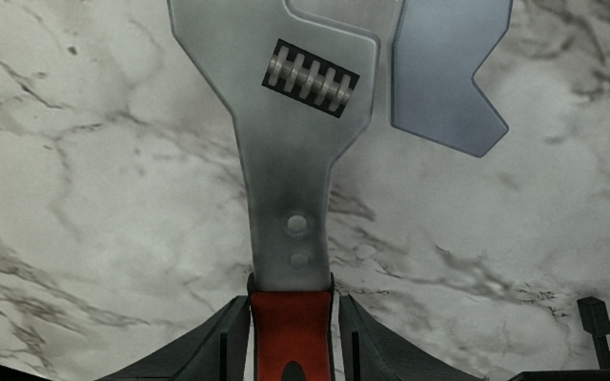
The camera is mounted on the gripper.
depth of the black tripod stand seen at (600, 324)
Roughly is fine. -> ~8 inches
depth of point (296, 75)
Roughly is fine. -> ~3 inches
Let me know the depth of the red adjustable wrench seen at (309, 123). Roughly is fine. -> ~4 inches
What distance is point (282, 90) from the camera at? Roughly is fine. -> ~4 inches
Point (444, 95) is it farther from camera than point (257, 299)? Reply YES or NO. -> NO
